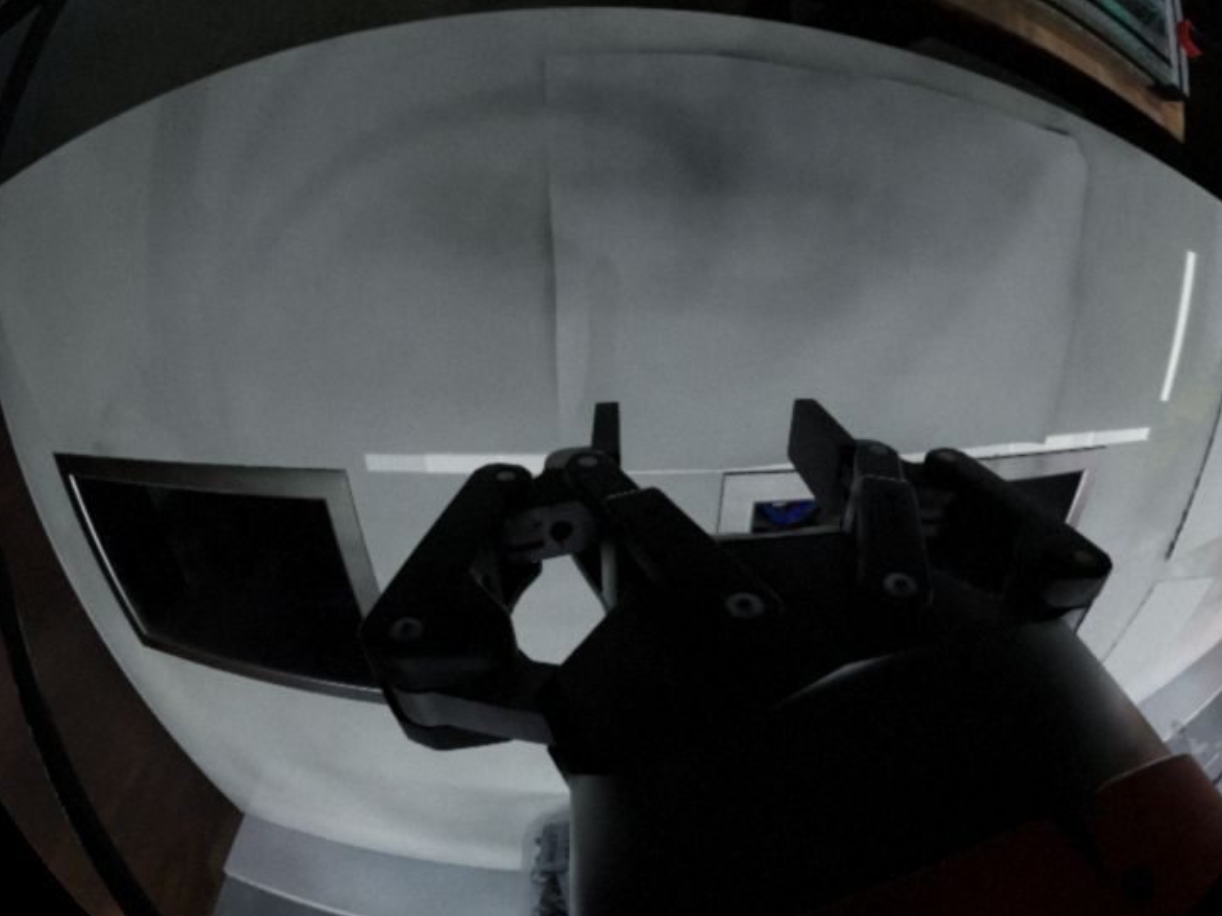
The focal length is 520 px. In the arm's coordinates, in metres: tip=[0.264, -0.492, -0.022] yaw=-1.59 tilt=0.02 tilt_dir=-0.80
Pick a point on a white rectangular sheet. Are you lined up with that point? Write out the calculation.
White rectangular sheet: pixel (788, 186)
Spot straight below the gripper: (680, 375)
Error right in the image ≈ 0.043 m
Error up in the image ≈ 0.081 m
Image right, in the arm's axes = (cos(yaw), sin(yaw)) = (cos(-1.59), sin(-1.59)) = (-0.019, -1.000)
Image up, in the arm's axes = (-sin(yaw), cos(yaw)) = (1.000, -0.019)
Move = error right * image right + error up * image up = 0.043 * (-0.019, -1.000) + 0.081 * (1.000, -0.019) = (0.080, -0.045) m
Goal = tip + move = (0.264, -0.492) + (0.080, -0.045) = (0.344, -0.537) m
Length of the move = sqrt(0.080^2 + (-0.045)^2) = 0.092 m
Lined up (within 0.02 m)? 0.092 >= 0.02, so no
